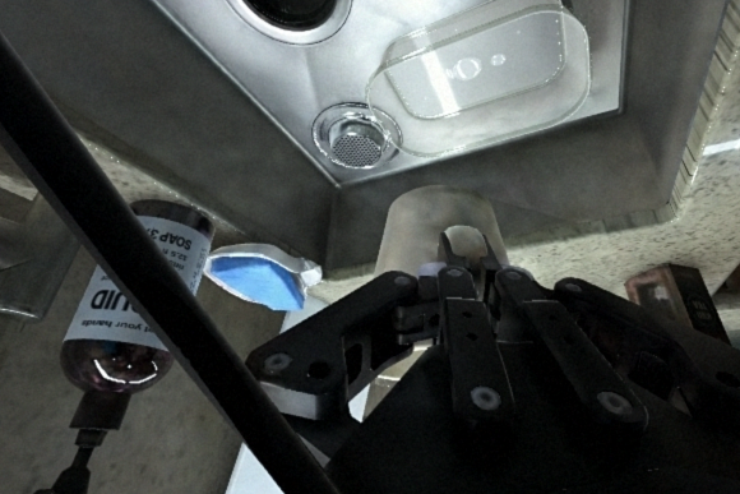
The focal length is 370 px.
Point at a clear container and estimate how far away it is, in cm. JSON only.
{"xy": [458, 87], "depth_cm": 40.6}
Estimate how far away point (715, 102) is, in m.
0.232
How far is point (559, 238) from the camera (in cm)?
39.3
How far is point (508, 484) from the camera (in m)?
0.064
